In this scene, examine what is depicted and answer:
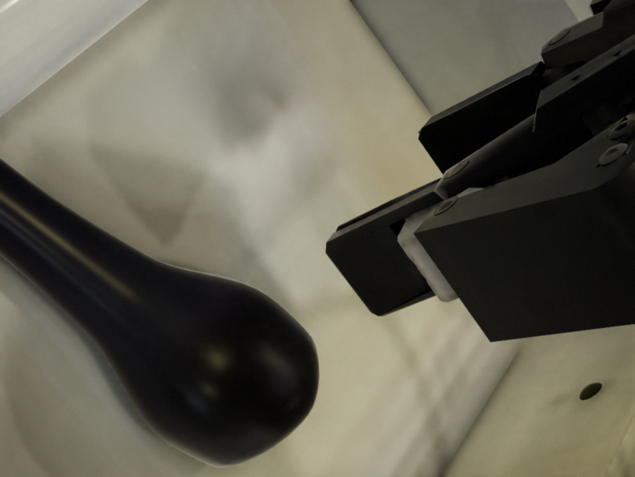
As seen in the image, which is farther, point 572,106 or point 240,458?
point 240,458

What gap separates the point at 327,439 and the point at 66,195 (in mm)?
113

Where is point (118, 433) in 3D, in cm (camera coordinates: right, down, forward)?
(-5.5, 5.4, 40.2)

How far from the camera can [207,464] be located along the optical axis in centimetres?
42.0

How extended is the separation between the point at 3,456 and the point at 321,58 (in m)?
0.197

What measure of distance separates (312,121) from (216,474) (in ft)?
0.442

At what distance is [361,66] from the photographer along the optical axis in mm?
522

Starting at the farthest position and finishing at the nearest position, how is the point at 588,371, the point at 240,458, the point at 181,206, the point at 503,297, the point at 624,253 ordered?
the point at 588,371, the point at 181,206, the point at 240,458, the point at 503,297, the point at 624,253

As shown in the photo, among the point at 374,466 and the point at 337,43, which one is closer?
the point at 374,466

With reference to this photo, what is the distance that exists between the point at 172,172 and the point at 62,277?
75mm

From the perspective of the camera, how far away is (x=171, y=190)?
1.453 feet

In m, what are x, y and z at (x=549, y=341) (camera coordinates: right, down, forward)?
(0.083, 0.037, 0.521)

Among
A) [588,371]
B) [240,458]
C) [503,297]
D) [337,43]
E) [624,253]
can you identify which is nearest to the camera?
[624,253]

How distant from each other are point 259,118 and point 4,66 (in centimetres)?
29.3

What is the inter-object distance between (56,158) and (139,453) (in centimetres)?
8.8

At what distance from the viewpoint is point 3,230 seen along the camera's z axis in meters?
0.376

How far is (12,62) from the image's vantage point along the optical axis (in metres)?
0.188

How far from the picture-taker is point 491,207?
0.820 ft

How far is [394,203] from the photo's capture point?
0.307 metres

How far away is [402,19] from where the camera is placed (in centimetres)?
52.2

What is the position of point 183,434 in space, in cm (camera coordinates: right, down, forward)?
(-3.6, 5.3, 38.8)

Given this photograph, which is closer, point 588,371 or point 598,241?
point 598,241

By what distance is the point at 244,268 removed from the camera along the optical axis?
45.3 centimetres
